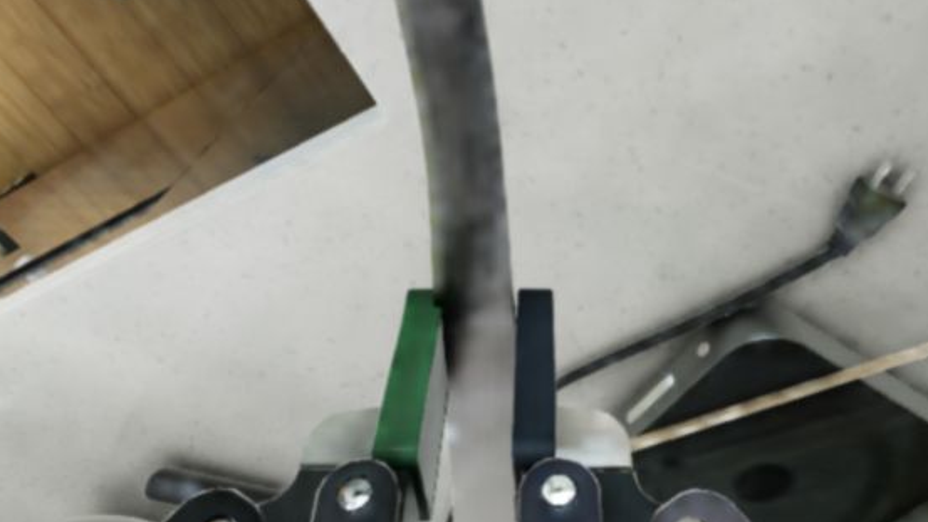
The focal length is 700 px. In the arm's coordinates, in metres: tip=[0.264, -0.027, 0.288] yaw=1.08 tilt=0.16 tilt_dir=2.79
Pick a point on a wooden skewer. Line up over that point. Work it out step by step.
Wooden skewer: at (680, 428)
Where the gripper would land: (521, 33)
Gap right in the image ≈ 0.086 m
Gap up in the image ≈ -0.203 m
Image right, in the arm's axes = (cos(yaw), sin(yaw)) = (cos(1.08), sin(1.08)) = (0.471, 0.882)
Image up, in the arm's axes = (-sin(yaw), cos(yaw)) = (-0.882, 0.471)
Move = gap right · image right + gap up · image up = 0.086 · (0.471, 0.882) + (-0.203) · (-0.882, 0.471) = (0.220, -0.020) m
New position = tip + move = (0.264, -0.027) + (0.220, -0.020) = (0.484, -0.047) m
Distance to move = √(0.220² + (-0.020)²) = 0.221 m
Lined up before the move (within 0.02 m)? 0.221 ≥ 0.02, so no
